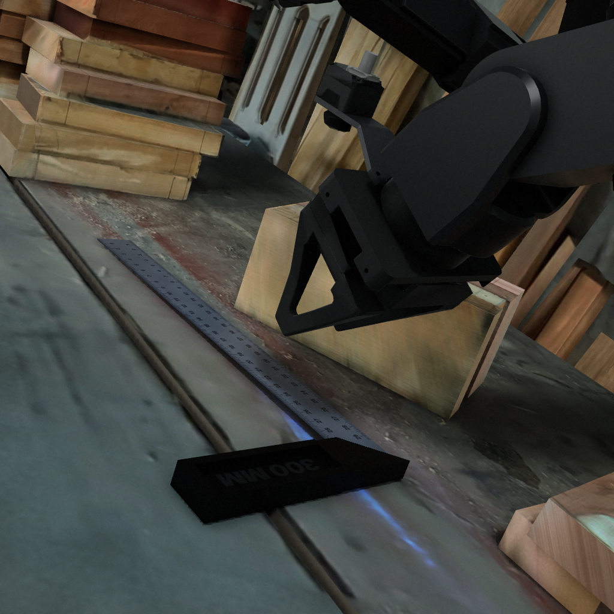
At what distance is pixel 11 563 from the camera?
1.031 ft

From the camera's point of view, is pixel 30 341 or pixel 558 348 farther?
pixel 558 348

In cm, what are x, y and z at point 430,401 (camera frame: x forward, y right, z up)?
(56.3, 8.4, -6.4)

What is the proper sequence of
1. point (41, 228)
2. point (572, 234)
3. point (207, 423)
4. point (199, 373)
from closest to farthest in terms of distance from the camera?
point (207, 423)
point (199, 373)
point (41, 228)
point (572, 234)

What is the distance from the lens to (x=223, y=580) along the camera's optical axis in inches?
13.53

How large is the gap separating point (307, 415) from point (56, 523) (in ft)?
0.583

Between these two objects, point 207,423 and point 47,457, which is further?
point 207,423

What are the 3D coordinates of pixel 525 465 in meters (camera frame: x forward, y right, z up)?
(0.535, 0.141, -0.102)

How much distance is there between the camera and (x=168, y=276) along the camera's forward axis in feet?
2.049

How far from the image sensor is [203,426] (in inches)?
18.10

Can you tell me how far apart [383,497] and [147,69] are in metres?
0.529

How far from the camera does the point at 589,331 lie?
2188 millimetres

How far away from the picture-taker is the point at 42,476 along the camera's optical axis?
36.7cm

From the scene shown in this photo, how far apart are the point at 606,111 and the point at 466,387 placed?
0.269 meters

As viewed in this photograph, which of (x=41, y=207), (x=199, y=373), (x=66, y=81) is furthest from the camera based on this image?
(x=66, y=81)

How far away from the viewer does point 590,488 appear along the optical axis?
423 millimetres

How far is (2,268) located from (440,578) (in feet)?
1.127

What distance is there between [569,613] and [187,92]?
626mm

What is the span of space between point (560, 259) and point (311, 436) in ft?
5.670

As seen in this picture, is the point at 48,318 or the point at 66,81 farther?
the point at 66,81

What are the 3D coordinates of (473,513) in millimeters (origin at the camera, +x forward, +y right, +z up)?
(459, 92, -114)

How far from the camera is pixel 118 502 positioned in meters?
0.367

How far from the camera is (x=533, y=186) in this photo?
417mm
